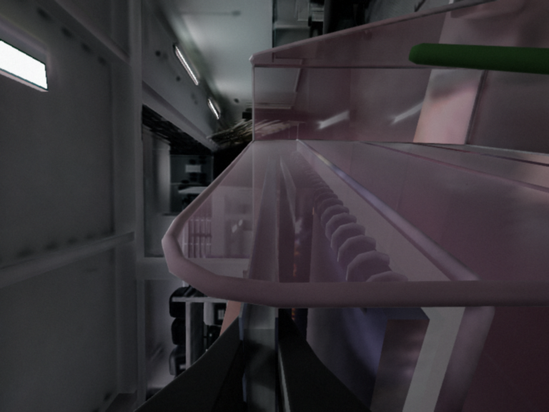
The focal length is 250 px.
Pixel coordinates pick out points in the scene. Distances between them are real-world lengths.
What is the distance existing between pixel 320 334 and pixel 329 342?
0.017m

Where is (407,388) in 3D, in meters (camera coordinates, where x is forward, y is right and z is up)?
(0.054, 0.028, -0.039)

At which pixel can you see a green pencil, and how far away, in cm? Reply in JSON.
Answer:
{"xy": [448, 54], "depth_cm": 12.5}

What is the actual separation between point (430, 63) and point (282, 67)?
0.206 metres

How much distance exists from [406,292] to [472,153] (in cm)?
25.1

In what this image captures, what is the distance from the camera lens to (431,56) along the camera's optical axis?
12.9 cm

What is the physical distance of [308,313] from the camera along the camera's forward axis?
146mm

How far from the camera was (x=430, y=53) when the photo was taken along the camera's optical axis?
0.129 metres

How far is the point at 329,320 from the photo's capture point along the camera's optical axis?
0.094 metres

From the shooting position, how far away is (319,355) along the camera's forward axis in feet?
0.371

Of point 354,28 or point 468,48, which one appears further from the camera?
point 354,28

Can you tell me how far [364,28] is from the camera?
0.175m

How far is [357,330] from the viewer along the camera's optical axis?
0.211 feet

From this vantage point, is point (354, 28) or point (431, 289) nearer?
point (431, 289)

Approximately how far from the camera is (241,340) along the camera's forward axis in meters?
0.059

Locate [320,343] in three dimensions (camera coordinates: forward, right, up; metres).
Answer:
(0.110, 0.020, -0.060)

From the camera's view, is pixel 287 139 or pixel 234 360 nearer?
pixel 234 360

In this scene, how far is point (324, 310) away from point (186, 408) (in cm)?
7.5
